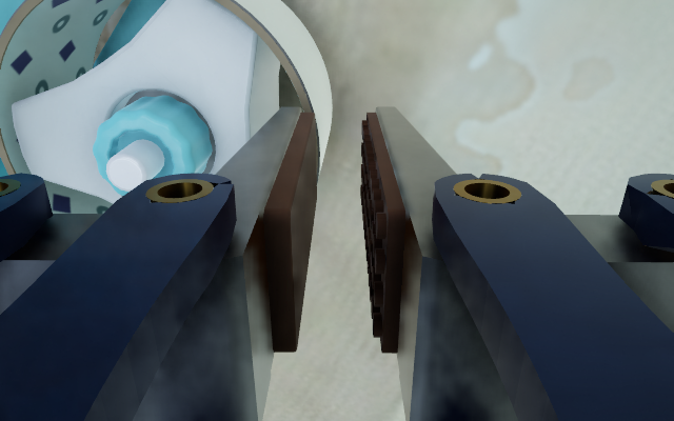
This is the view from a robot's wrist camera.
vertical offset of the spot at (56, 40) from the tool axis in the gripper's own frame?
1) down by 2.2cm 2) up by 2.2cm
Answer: 2) up by 2.2cm
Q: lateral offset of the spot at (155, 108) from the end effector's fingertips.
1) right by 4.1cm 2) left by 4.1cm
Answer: 2) left by 4.1cm
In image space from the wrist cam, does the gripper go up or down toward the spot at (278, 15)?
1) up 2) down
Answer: 1) up
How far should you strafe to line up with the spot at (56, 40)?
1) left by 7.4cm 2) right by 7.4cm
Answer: 1) left by 7.4cm
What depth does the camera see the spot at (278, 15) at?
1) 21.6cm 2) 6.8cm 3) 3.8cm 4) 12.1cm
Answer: 4) 12.1cm
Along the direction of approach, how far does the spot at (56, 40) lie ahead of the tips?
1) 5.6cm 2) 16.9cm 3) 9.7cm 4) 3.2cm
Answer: 4) 3.2cm
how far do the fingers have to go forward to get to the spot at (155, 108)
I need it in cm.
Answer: 0.8cm
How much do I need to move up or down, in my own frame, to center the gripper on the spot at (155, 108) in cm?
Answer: up by 0.9cm
